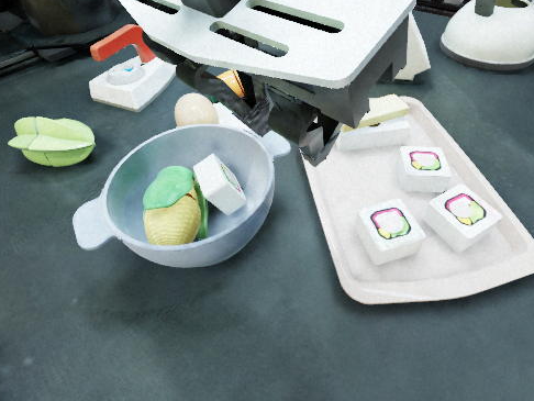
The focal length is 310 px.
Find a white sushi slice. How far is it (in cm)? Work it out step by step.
Pixel: (388, 229)
Opposite edges: (362, 243), (414, 217)
Span in the image = sqrt((414 - 362)^2 + (243 - 217)^2) = 58 px
Physical span ≈ 4.2 cm
Depth = focal length * physical span / span in the image = 310 * 4.2 / 58 = 22.4 cm
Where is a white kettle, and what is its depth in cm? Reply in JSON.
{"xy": [515, 34], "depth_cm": 38.4}
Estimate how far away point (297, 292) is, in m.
0.214
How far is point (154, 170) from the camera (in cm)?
25.9
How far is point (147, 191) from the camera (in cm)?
22.2
